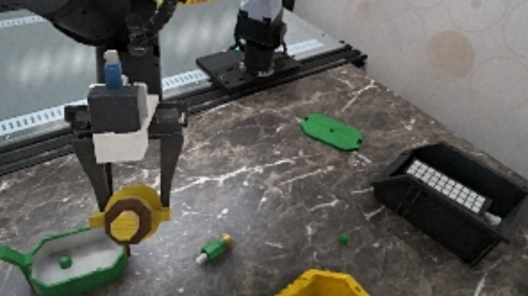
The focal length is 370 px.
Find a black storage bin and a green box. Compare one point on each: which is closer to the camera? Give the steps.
Black storage bin: pixel (511, 207), depth ≈ 53.6 cm
Green box: pixel (72, 243), depth ≈ 45.9 cm
Comparison: 45.9 < 53.6
Closer to the camera: green box
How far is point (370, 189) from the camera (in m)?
0.591
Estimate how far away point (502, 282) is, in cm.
49.1
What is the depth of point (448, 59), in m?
0.757
